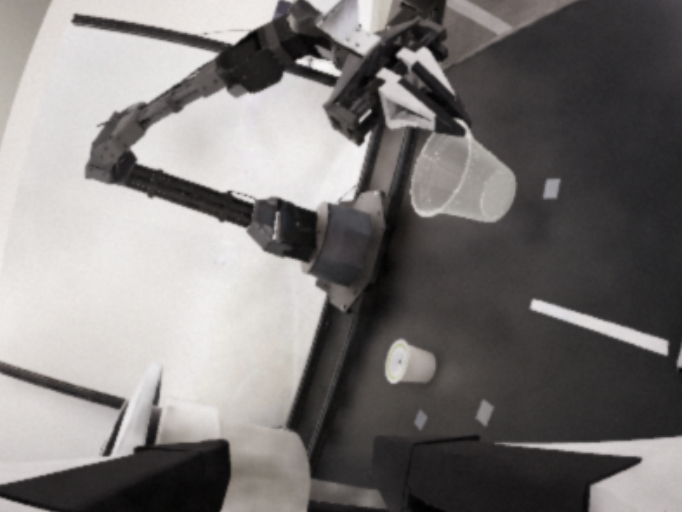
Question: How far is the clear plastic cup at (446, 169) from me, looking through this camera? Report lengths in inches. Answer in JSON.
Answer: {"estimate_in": 16.7}

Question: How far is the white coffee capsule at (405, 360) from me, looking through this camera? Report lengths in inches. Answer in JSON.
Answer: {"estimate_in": 18.0}

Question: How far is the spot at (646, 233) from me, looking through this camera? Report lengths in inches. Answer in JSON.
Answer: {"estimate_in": 10.3}

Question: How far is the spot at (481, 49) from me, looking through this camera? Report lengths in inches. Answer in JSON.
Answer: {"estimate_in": 21.6}

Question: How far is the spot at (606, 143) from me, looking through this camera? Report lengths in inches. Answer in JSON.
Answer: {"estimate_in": 12.4}

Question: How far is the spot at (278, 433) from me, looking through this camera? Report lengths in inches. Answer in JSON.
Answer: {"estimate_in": 9.2}

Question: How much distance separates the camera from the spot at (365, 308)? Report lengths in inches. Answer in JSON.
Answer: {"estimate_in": 25.2}

